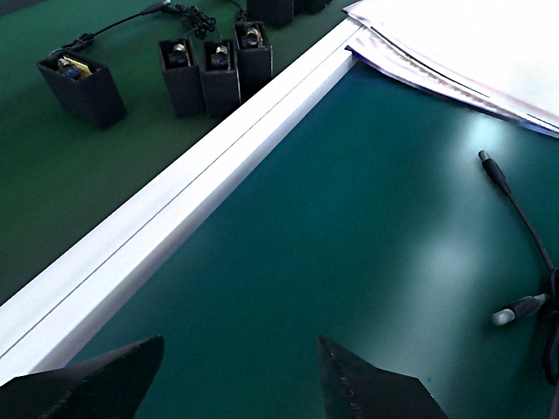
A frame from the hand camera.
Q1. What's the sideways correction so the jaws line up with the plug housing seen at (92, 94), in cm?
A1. 12.2 centimetres to the left

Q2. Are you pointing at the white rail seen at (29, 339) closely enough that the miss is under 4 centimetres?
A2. no

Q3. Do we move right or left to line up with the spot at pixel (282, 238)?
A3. right

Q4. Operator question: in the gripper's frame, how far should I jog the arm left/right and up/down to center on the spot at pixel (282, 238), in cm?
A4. 1.2 centimetres to the right, 1.8 centimetres up

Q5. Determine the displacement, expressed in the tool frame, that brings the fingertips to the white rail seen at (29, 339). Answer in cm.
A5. 9.5 centimetres to the left, 1.9 centimetres down, 4.8 centimetres forward

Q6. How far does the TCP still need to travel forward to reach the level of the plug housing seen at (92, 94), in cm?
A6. 14.4 centimetres

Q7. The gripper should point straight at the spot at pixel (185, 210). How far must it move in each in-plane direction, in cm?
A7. 4.1 centimetres to the left, 3.4 centimetres up

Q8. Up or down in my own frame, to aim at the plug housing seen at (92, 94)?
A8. up

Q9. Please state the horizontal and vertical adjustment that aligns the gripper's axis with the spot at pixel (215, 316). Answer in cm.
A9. 2.1 centimetres to the left, 1.7 centimetres down

